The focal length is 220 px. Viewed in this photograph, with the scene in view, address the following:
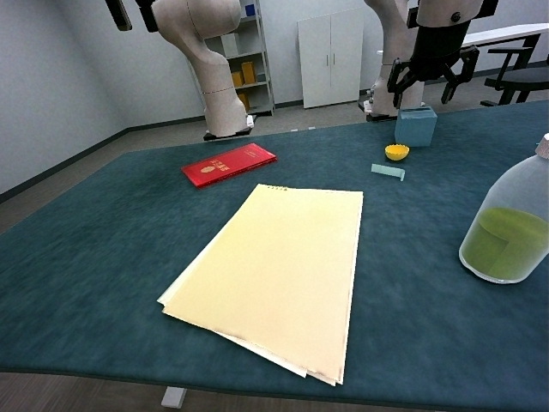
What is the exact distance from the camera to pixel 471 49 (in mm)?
399

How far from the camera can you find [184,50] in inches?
25.32

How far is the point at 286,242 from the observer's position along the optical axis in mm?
329

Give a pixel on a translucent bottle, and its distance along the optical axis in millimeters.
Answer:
(515,238), 204 millimeters

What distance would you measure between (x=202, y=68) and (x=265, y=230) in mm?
587

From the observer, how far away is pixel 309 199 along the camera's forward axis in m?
0.406

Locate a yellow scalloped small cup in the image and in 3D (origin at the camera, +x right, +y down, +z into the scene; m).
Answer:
(395, 155), at (0.264, -0.109, 0.470)

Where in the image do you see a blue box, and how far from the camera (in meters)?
[419, 128], 0.500 meters

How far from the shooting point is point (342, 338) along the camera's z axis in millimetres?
215

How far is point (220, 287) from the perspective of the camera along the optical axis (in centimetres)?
29.1

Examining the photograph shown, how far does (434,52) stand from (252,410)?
1.112m

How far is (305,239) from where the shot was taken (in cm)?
32.5

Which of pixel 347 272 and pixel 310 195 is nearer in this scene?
pixel 347 272

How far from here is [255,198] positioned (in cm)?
44.0

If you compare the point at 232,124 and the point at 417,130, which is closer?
the point at 417,130

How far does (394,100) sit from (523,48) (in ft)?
6.321

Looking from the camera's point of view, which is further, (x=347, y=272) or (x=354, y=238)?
(x=354, y=238)

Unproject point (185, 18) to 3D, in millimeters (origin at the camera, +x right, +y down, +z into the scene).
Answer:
(-243, -512, 591)

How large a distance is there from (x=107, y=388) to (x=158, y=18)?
134.0 cm

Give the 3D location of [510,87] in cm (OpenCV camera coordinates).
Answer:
(180.1, -90.6, 164.9)

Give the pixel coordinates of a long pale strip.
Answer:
(401,172)

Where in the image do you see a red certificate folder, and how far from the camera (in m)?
(259,156), 0.605 m
